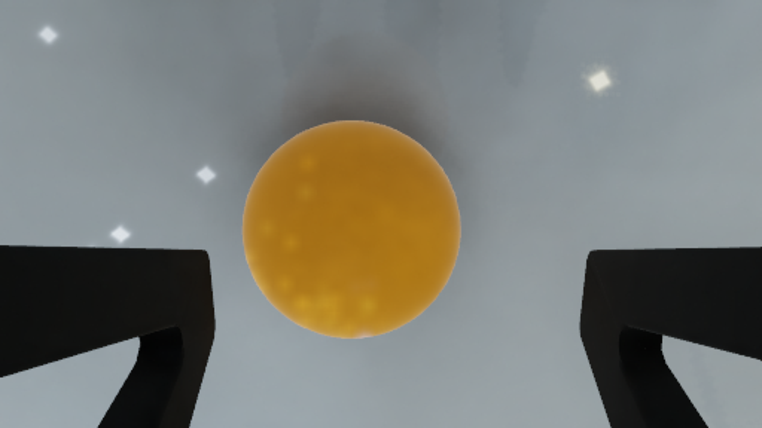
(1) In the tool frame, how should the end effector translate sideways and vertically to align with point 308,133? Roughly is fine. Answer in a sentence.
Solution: It's 2 cm to the left and 2 cm up in the gripper's frame.
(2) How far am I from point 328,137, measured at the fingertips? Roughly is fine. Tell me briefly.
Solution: 3 cm, roughly.
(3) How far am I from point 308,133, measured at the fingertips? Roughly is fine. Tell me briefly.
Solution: 3 cm, roughly.
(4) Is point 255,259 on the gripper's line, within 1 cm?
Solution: No
